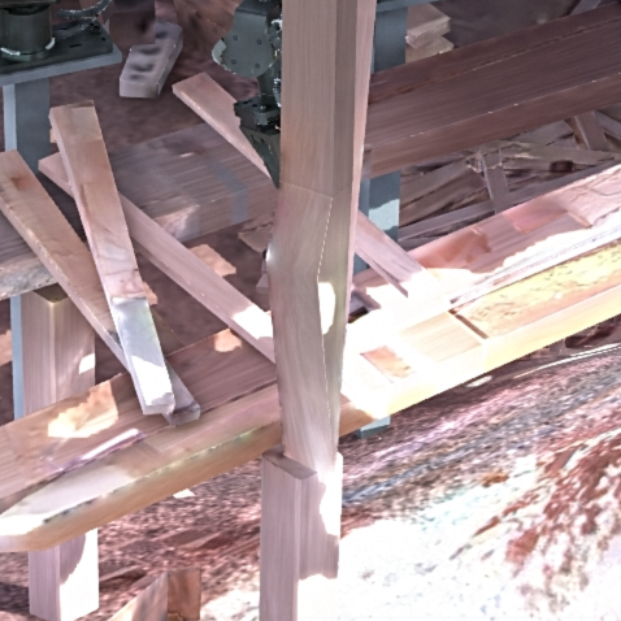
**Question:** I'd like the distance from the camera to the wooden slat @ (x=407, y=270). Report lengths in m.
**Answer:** 3.58 m

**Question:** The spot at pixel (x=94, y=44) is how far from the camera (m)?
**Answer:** 3.96 m

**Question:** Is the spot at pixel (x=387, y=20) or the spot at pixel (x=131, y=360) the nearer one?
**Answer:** The spot at pixel (x=131, y=360)

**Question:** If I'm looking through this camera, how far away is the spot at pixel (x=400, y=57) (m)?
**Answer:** 4.15 m

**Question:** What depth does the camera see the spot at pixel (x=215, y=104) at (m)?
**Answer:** 3.83 m

